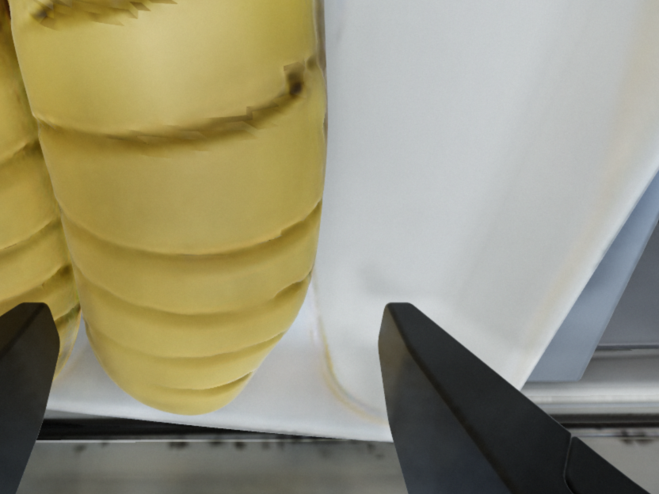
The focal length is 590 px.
1. How big is the sideways gap from the hand to the pastry at 150,128, and which way, in centimeters? No need to be exact.
left 1
2. Give me the fingertip distance to point 321,189. Answer in centimeters. No need to be exact. Just the number.
3
3. Does point 115,98 sit on the left-hand side of the gripper in this picture?
yes
4. What forward distance along the tool axis separates the fingertips from the pastry at 150,128, in centimeters? No need to be exact. Just the number.
1
